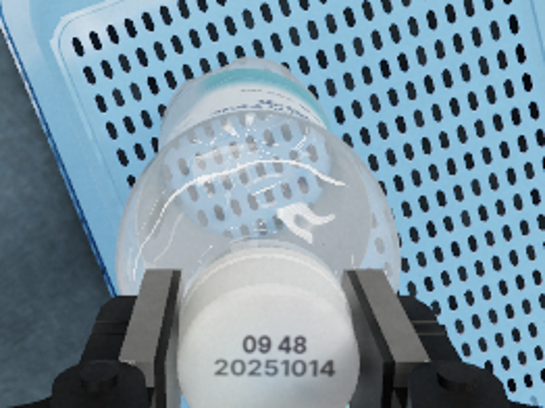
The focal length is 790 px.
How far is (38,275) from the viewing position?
43.8cm

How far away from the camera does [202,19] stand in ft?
0.990

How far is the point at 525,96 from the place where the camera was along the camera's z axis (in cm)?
31.8

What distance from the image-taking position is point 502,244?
0.337 m

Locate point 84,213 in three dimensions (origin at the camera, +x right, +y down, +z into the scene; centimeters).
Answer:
(-10.3, 0.5, 42.4)

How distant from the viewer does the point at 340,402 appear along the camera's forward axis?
12.7 cm

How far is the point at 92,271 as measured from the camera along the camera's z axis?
0.439 m

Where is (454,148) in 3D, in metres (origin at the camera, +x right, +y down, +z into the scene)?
(0.073, -0.022, 0.323)

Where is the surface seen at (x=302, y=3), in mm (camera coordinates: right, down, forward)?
(15, -102, 399)

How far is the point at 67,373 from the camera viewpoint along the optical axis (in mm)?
104

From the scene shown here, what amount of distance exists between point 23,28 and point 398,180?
21.2 centimetres

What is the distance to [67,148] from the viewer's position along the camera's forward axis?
413 mm

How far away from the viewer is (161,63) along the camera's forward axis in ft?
1.005
